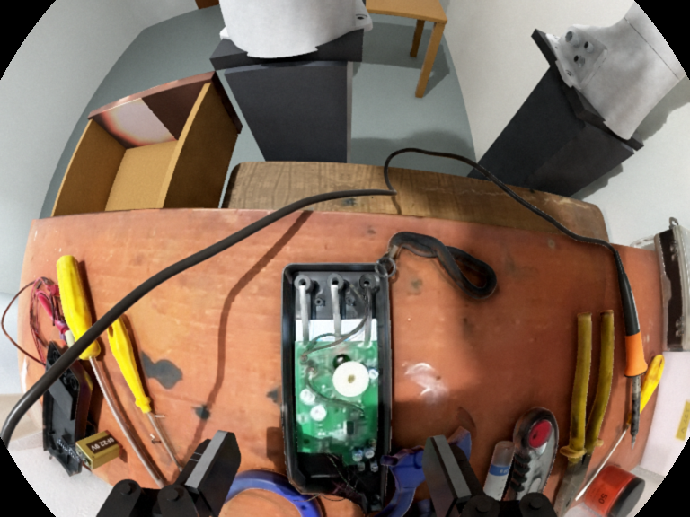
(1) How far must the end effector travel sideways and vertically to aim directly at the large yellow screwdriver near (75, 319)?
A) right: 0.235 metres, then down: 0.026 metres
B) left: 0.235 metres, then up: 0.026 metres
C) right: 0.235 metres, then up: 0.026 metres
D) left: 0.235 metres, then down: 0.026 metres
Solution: B
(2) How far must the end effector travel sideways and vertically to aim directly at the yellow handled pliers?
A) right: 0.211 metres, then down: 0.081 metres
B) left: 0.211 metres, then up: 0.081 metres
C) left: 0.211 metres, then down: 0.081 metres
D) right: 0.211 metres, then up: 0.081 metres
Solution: A
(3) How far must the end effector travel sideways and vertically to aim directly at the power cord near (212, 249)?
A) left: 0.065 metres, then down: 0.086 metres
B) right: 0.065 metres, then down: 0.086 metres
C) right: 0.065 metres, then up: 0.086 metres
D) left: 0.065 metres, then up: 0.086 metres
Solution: D
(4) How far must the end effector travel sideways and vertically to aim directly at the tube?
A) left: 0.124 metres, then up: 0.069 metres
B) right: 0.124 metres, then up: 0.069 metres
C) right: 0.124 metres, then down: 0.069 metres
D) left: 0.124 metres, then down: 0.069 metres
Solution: C
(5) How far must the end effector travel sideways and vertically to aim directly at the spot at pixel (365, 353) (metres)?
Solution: Right: 0.019 metres, then up: 0.020 metres
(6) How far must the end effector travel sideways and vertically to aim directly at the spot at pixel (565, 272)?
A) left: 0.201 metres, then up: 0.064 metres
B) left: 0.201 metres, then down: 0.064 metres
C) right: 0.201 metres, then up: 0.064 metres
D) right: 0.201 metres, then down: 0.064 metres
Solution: C
